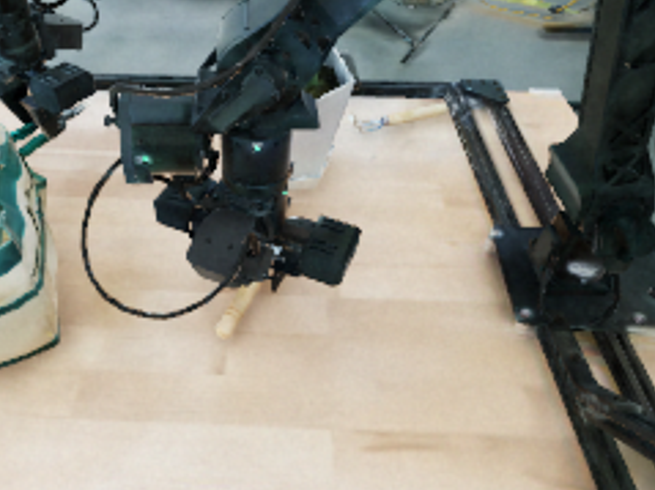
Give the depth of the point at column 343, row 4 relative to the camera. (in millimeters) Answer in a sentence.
The point at column 343, row 4 is at a depth of 321 millimetres.

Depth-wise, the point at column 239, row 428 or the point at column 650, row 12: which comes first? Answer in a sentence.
Looking at the point at column 239, row 428 and the point at column 650, row 12, the camera sits closer to the point at column 650, row 12.

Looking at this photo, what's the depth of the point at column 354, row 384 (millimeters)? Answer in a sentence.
The camera sees the point at column 354, row 384 at a depth of 498 millimetres.

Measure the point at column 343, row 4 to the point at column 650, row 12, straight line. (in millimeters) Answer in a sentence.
The real-world distance between the point at column 343, row 4 and the point at column 650, row 12 is approximately 194 millimetres.

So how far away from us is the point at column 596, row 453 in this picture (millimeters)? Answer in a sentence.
From the viewpoint of this photo, the point at column 596, row 453 is 466 millimetres away.

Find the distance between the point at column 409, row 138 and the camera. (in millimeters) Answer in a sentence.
The z-distance from the camera to the point at column 409, row 138 is 763 millimetres.

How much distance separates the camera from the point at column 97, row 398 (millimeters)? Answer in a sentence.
The range from the camera to the point at column 97, row 398 is 453 millimetres.

